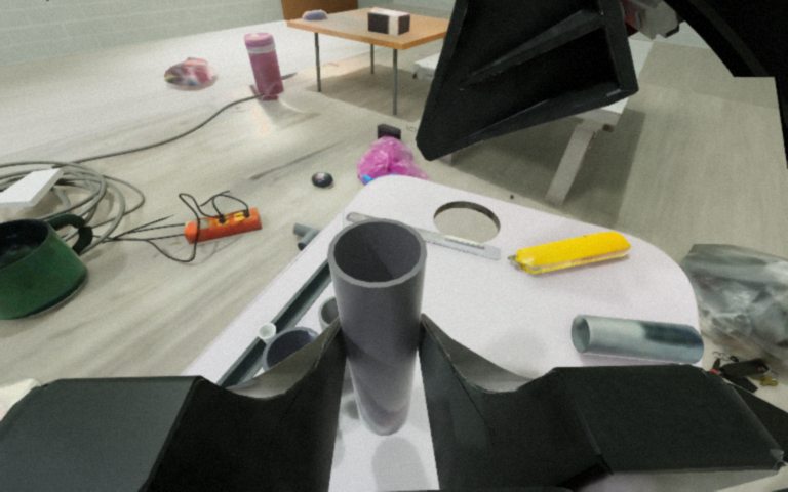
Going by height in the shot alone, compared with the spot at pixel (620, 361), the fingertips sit higher.
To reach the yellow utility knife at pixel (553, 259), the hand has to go right.
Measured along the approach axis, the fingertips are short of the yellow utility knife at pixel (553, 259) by 14.9 cm.
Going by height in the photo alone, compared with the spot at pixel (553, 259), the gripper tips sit lower.
